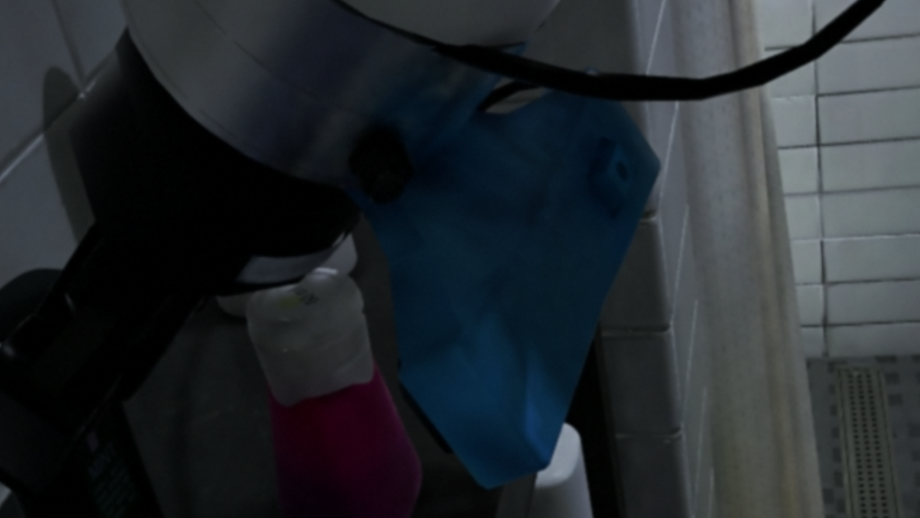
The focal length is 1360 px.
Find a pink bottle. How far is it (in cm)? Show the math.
Pixel: (338, 435)
Edges: (273, 447), (393, 405)
Apparent size = √((393 - 273)² + (447 - 405)²) = 127 px
Real size ≈ 4.5 cm
Depth = focal length · real size / apparent size = 1360 · 4.5 / 127 = 48.2 cm
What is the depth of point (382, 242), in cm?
31.2
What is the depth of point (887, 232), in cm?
191.0
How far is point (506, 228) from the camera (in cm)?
32.0
